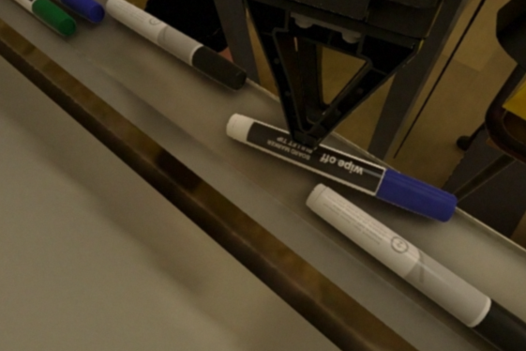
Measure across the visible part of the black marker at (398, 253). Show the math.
True size ≈ 1.7 cm
Endpoints: (389, 267), (407, 241)
Apparent size = √((407 − 389)² + (267 − 241)²) = 32 px
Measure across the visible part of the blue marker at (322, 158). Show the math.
True size ≈ 9.9 cm
Endpoints: (228, 121), (381, 182)
Apparent size = √((381 − 228)² + (182 − 121)²) = 165 px
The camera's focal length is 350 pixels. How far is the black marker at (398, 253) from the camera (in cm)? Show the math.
Distance = focal length × true size ÷ apparent size = 350 × 1.7 ÷ 32 = 18.6 cm
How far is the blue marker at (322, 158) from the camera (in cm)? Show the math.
Distance = focal length × true size ÷ apparent size = 350 × 9.9 ÷ 165 = 21.0 cm
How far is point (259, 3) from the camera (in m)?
0.142
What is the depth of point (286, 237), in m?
0.208
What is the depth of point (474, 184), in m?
0.526
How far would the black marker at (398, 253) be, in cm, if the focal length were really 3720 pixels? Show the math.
Distance = focal length × true size ÷ apparent size = 3720 × 1.7 ÷ 32 = 197.6 cm
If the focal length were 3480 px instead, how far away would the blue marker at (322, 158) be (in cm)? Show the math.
Distance = focal length × true size ÷ apparent size = 3480 × 9.9 ÷ 165 = 208.8 cm
